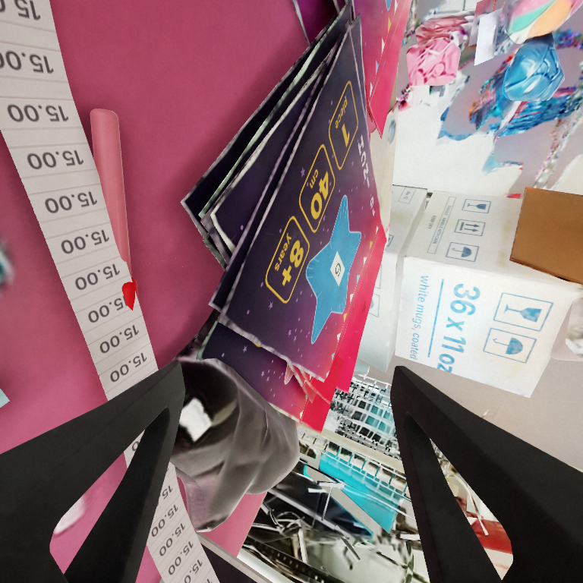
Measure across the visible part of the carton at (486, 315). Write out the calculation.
Physical size ≈ 43.1 cm
Edges: (477, 381), (505, 197)
Apparent size = sqrt((505 - 477)^2 + (381 - 197)^2) = 186 px
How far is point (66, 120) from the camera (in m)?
0.101
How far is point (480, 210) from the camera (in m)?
0.781
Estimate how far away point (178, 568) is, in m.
0.165
